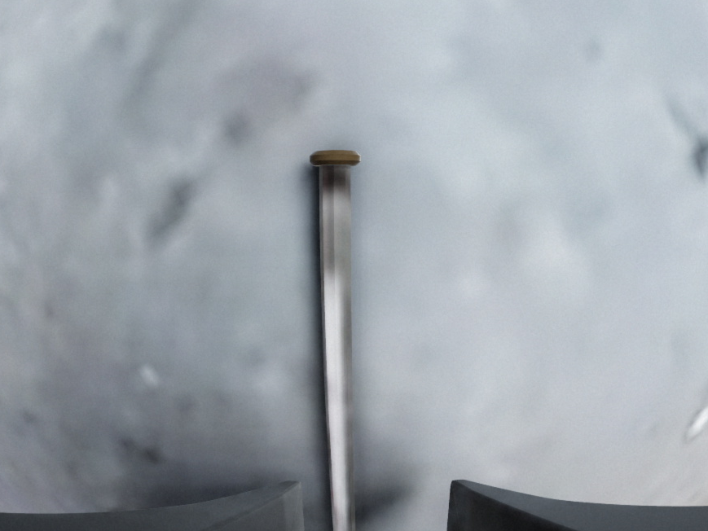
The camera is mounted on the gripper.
Compare the surface at x=673, y=508 with the surface at x=450, y=514: which one is closer to the camera?
(a) the surface at x=673, y=508 (b) the surface at x=450, y=514
-> (a)
Estimate the distance that separates the thin metal nail at x=338, y=414 and the surface at x=332, y=201. No need to be exact.
-> 4 cm
Need to know the nearer one: the thin metal nail at x=338, y=414 or the surface at x=655, y=529.
(a) the thin metal nail at x=338, y=414 (b) the surface at x=655, y=529
-> (b)
Where along the depth axis is the surface at x=679, y=530, counting from the camera? No need to be exact.
-> 2 cm
How far is the surface at x=332, y=201 from me, looking through this camera?
(a) 7 cm (b) 3 cm (c) 4 cm
-> (a)
